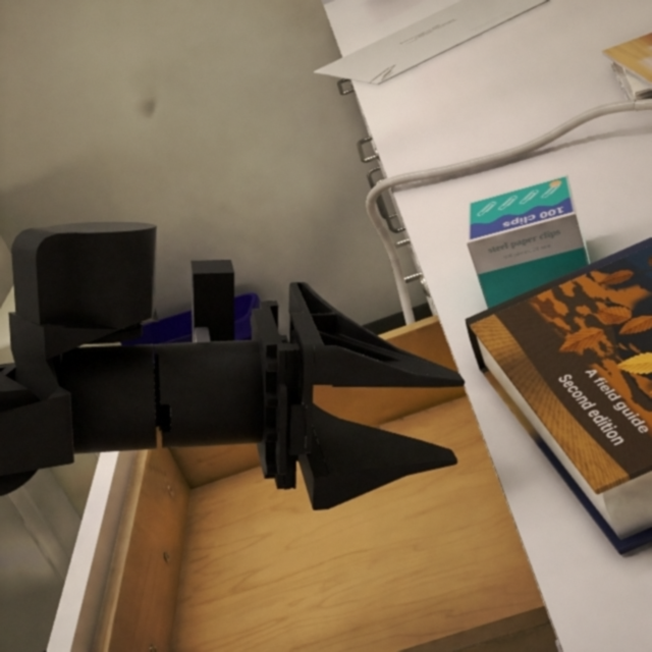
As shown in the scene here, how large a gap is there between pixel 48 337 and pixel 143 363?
0.05m

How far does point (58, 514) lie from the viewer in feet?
5.76

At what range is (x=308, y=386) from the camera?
0.48m

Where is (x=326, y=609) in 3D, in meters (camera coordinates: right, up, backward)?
(0.000, -0.209, -0.706)

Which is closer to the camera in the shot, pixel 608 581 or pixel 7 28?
pixel 608 581

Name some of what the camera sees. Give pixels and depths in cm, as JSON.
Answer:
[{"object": "white paper sheet", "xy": [365, 60], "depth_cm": 144.9}]

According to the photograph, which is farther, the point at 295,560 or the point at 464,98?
the point at 464,98

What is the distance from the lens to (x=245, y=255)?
232.0 centimetres

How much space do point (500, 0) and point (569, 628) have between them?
1240 millimetres

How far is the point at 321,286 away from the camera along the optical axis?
236.9cm

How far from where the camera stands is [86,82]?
2.12 meters

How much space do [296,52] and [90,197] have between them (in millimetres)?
584

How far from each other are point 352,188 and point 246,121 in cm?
29.5

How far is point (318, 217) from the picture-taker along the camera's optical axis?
2.29 meters

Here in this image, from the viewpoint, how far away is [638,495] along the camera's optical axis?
0.44 metres

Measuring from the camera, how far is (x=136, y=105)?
214.4 cm

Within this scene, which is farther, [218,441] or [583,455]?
[218,441]

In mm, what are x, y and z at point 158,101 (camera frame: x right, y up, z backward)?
(-375, 502, -2143)
